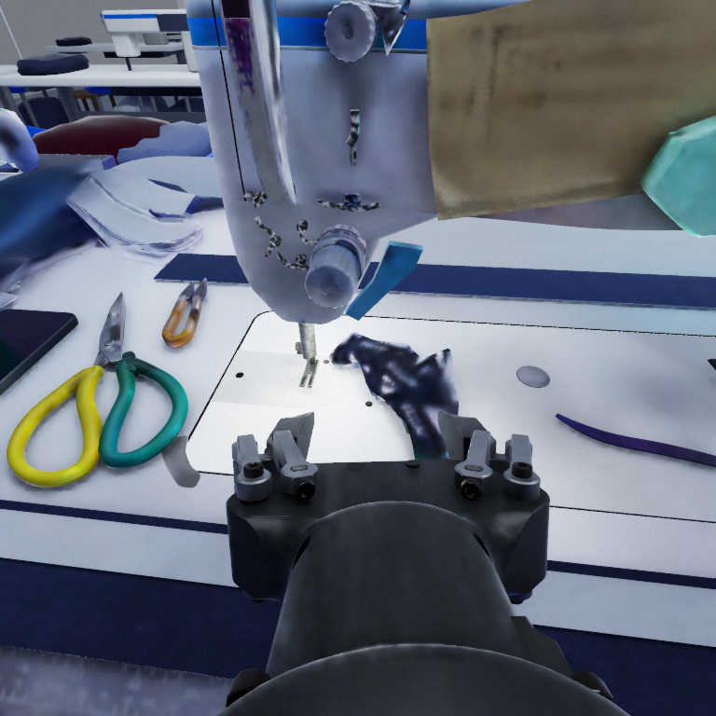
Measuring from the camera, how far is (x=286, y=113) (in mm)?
168

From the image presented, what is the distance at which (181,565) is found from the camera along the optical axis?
7.99 inches

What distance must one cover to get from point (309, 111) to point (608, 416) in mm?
257

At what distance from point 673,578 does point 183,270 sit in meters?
0.453

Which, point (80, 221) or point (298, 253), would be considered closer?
point (298, 253)

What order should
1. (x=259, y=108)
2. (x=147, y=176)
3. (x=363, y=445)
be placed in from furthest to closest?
1. (x=147, y=176)
2. (x=363, y=445)
3. (x=259, y=108)

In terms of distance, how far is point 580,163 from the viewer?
155 mm

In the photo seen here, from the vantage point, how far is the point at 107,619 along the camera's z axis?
0.607 feet

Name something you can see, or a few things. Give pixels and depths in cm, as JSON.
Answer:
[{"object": "black white fabric scrap", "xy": [417, 409], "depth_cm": 26.7}]

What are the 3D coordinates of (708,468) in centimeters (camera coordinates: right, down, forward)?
(20.7, 6.5, 24.6)

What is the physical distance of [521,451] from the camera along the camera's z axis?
5.34 inches

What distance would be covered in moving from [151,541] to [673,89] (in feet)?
0.953

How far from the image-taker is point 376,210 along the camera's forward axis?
0.186 metres

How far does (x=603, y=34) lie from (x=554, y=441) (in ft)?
0.680

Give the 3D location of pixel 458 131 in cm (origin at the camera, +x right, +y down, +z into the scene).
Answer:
(3.7, -8.3, 15.2)

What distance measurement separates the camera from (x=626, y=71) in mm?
139

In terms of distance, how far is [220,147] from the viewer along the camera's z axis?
181 mm

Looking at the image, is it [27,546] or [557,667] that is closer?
[557,667]
